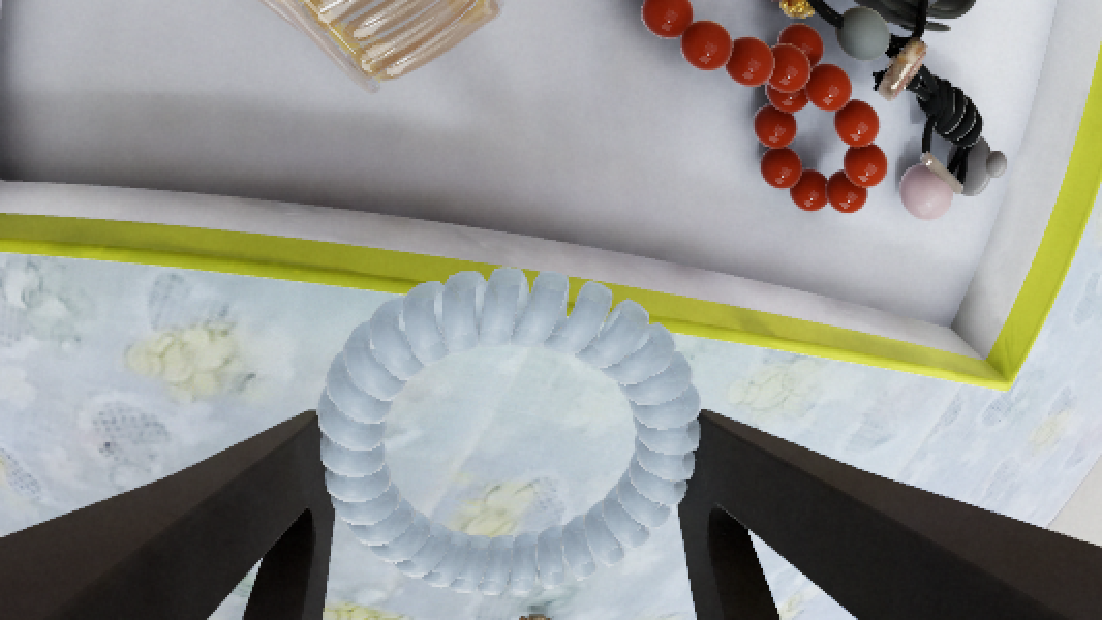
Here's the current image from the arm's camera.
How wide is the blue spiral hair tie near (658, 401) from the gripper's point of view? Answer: 0.049 m
